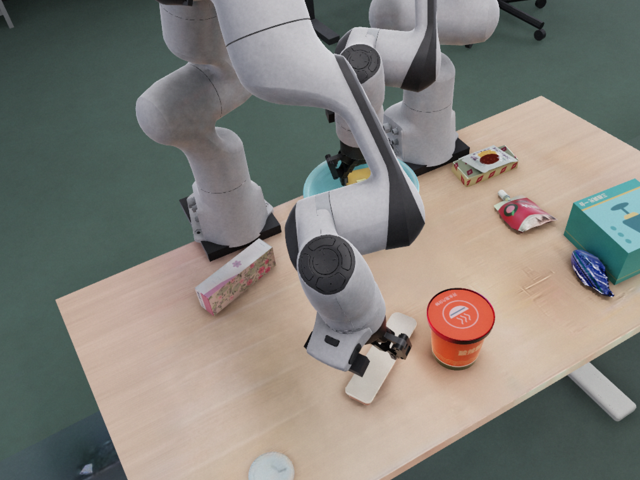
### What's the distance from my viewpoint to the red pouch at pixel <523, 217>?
It's about 125.9 centimetres away.

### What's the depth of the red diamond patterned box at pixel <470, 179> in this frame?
Around 136.3 centimetres.

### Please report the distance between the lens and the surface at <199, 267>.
Its depth is about 126.8 centimetres.

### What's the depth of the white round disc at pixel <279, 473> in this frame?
Looks like 93.7 centimetres.

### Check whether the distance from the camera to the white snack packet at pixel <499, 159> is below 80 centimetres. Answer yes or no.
No.

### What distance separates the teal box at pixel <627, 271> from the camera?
112.9 centimetres or so.

